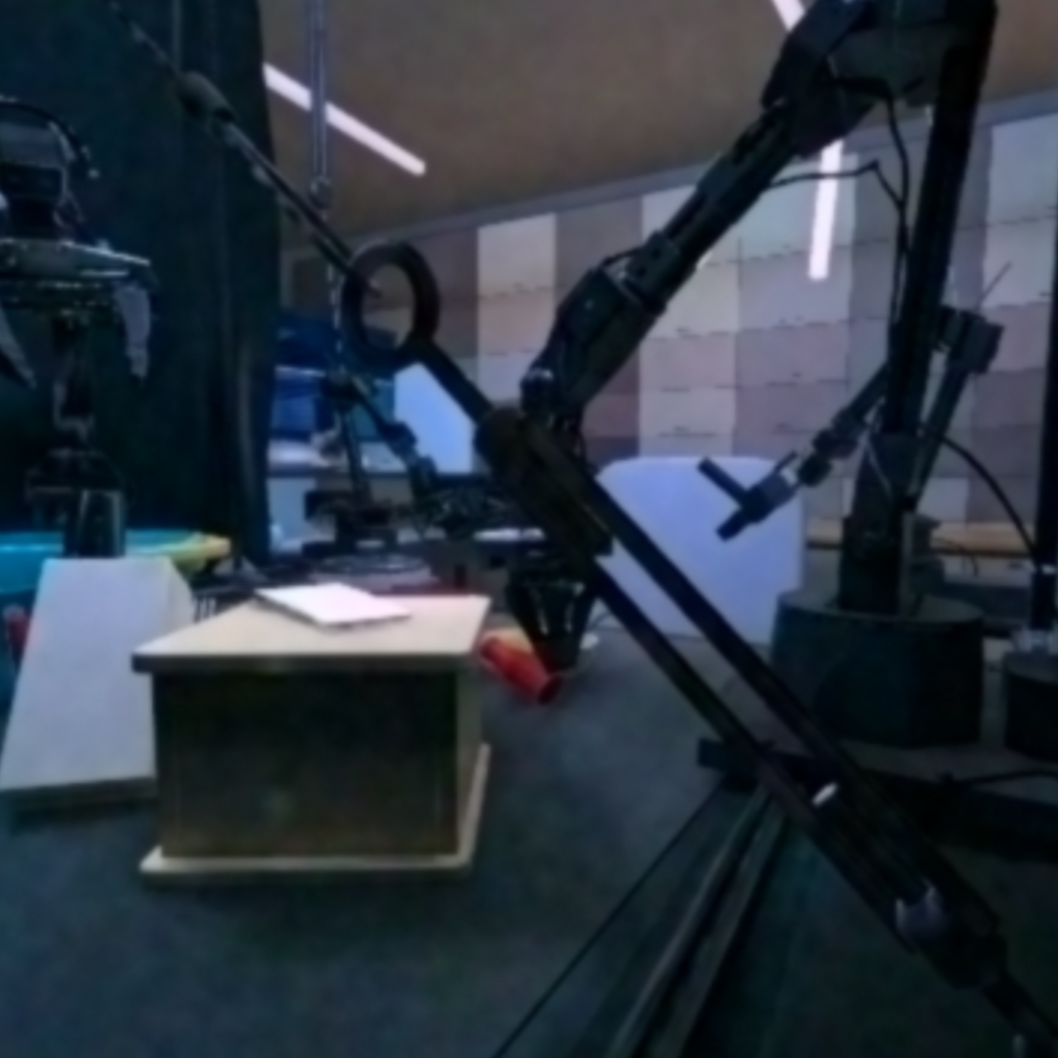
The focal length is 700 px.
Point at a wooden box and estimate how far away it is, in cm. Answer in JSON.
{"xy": [249, 787], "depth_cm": 32.0}
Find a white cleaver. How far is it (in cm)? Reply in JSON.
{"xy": [348, 608], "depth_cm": 38.4}
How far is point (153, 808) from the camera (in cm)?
39.6
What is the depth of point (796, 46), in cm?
40.6
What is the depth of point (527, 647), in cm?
64.7
